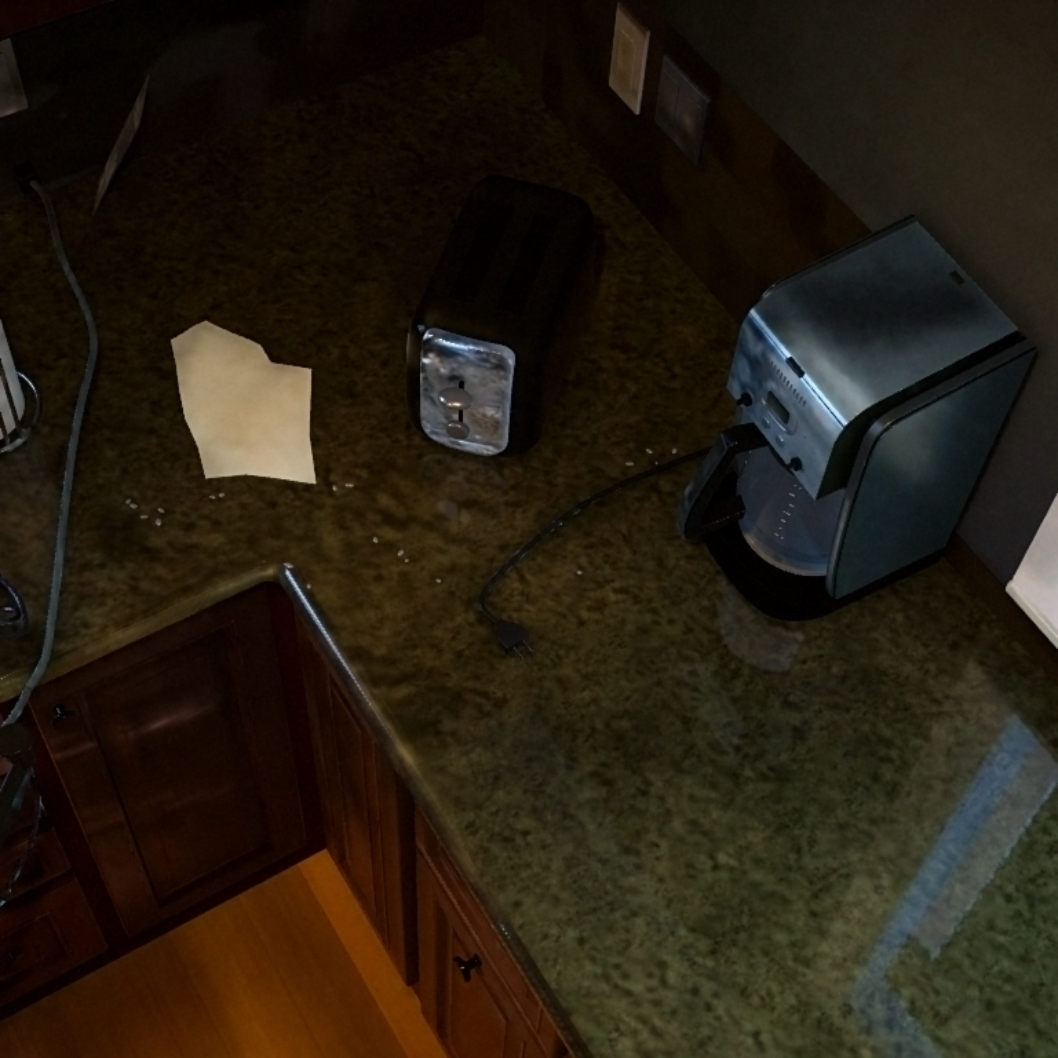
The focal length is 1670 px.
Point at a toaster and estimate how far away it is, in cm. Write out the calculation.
Pixel: (539, 240)
Edge pixels: (450, 447), (548, 185)
Size in pixels = sqrt((548 - 450)^2 + (447 - 185)^2) = 280 px
Real size: about 31.2 cm
Distance = focal length * real size / size in pixels = 1670 * 31.2 / 280 = 186.1 cm
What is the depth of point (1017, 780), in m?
1.67
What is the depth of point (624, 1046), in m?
1.50
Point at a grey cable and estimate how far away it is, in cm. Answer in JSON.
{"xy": [47, 645], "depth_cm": 168.9}
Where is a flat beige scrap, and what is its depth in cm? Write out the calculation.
Pixel: (248, 408)
Edge pixels: (181, 405), (309, 400)
Size in pixels = sqrt((309 - 181)^2 + (405 - 400)^2) = 128 px
Real size: about 14.3 cm
Distance = focal length * real size / size in pixels = 1670 * 14.3 / 128 = 186.6 cm
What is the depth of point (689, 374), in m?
1.95
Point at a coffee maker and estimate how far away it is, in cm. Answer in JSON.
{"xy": [911, 354], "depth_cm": 150.7}
